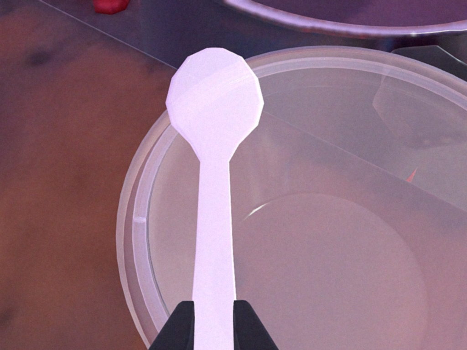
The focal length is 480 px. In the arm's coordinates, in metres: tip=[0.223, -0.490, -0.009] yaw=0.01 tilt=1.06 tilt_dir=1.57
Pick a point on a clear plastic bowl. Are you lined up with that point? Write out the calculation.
Clear plastic bowl: pixel (163, 315)
Going straight down, the gripper lands at: (212, 346)
Error right in the picture ~ -0.013 m
Error up in the picture ~ 0.008 m
Picture right, in the arm's axes = (cos(yaw), sin(yaw)) = (cos(0.01), sin(0.01)) = (1.000, 0.010)
Picture up, in the arm's axes = (-sin(yaw), cos(yaw)) = (-0.010, 1.000)
Move = error right * picture right + error up * picture up = -0.013 * (1.000, 0.010) + 0.008 * (-0.010, 1.000) = (-0.013, 0.008) m
New position = tip + move = (0.223, -0.490) + (-0.013, 0.008) = (0.210, -0.482) m
Length of the move = sqrt((-0.013)**2 + 0.008**2) = 0.015 m
Lined up (within 0.02 m)? 0.015 < 0.02, so yes
